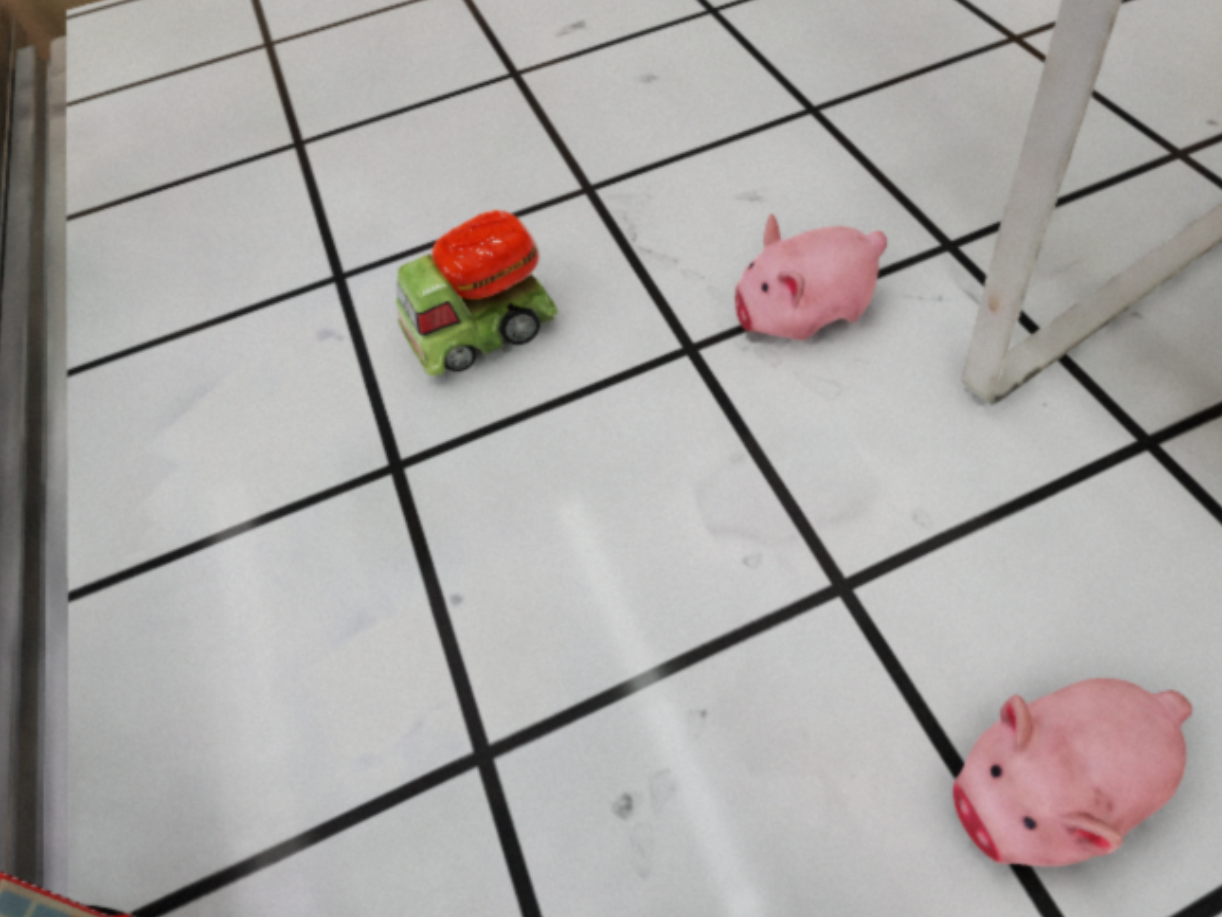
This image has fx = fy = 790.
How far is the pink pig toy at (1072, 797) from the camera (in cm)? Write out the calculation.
Physical size ≈ 3.5 cm
Edges: (1072, 684), (1072, 863)
Size in pixels = 863 − 684 = 179 px
Depth = focal length × physical size ÷ size in pixels = 790 × 3.5 ÷ 179 = 15.4 cm
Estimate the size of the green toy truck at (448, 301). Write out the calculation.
Physical size ≈ 5.0 cm
Edges: (399, 323), (537, 263)
Size in pixels = √((537 − 399)² + (323 − 263)²) = 150 px
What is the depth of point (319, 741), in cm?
19.7
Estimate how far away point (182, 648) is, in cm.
21.4
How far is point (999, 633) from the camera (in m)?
0.198
